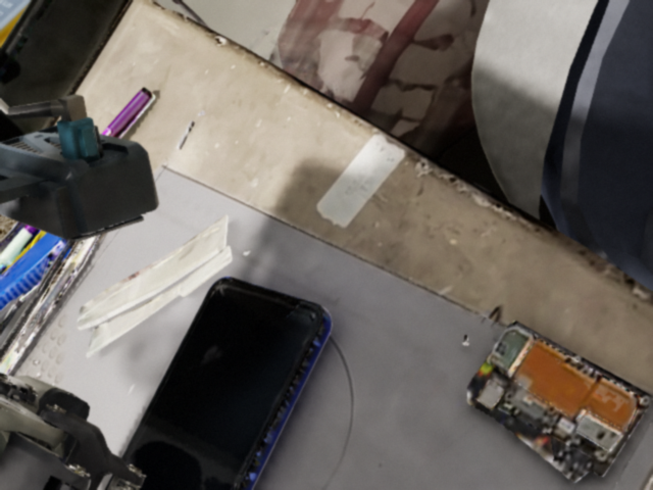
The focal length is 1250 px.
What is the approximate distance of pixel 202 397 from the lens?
513 mm

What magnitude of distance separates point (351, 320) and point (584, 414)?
0.121 metres

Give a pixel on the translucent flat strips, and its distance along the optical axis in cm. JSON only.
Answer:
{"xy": [166, 276], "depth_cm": 57.8}

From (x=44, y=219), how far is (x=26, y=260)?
22.8 centimetres

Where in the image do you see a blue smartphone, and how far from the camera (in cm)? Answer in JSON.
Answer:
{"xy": [266, 371], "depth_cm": 49.6}

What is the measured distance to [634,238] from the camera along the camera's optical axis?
800 mm

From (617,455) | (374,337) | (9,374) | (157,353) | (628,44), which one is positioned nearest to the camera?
(617,455)

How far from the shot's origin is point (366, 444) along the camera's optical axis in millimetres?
460

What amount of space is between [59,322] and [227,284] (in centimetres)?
13.0

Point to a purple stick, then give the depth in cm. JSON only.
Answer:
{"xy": [147, 98], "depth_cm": 66.4}

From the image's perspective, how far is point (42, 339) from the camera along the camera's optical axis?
2.068 ft

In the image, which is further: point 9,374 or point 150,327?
point 9,374

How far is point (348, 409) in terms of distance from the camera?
474mm

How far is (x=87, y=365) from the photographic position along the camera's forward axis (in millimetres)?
595

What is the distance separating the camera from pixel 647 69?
0.776 meters

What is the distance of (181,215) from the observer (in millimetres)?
603

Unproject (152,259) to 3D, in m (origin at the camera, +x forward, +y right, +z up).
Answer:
(0.601, -0.084, -0.007)

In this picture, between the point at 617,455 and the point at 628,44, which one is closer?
the point at 617,455

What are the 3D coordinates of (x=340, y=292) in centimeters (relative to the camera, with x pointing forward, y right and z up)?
(50.7, 0.6, -1.9)

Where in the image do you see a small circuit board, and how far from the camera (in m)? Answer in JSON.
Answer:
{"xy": [533, 382], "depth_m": 0.420}
